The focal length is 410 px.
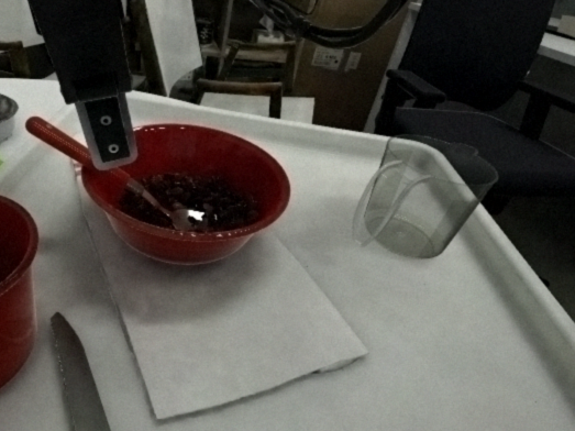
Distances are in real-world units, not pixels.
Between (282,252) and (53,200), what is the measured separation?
0.205 meters

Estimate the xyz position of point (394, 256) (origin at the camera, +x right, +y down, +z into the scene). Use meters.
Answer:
(0.081, 0.031, 0.394)

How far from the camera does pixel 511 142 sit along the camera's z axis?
149.3 cm

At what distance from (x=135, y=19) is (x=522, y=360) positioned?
3.530 feet

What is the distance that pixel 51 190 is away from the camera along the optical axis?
0.332m

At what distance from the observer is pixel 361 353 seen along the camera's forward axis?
293 millimetres

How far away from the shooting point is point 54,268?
0.269m

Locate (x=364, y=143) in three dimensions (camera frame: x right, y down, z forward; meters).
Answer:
(0.082, -0.094, 0.534)

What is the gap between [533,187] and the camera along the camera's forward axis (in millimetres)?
1308

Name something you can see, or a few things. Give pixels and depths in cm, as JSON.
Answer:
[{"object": "red bowl", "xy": [235, 165], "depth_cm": 37.4}, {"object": "spoon", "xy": [50, 133], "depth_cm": 25.4}, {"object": "clear pitcher", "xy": [418, 195], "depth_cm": 35.2}]

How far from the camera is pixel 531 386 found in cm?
32.2

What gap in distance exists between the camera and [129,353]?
0.241m

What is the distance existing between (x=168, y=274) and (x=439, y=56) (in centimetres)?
142.5

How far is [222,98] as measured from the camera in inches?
59.88
